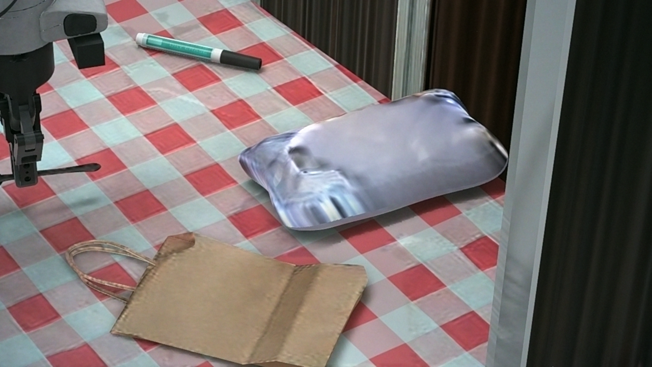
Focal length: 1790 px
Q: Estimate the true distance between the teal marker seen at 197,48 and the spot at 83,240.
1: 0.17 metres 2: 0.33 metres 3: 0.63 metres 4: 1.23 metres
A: 2
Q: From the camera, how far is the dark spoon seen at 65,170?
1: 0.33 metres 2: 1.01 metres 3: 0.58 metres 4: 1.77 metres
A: 4
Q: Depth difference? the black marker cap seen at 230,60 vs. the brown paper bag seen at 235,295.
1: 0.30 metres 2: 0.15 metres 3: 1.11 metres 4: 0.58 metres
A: 1
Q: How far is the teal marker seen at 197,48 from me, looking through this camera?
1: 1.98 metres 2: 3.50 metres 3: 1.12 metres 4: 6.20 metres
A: 1
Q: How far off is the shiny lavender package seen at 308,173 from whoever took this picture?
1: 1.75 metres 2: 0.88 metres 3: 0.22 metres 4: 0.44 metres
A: 1
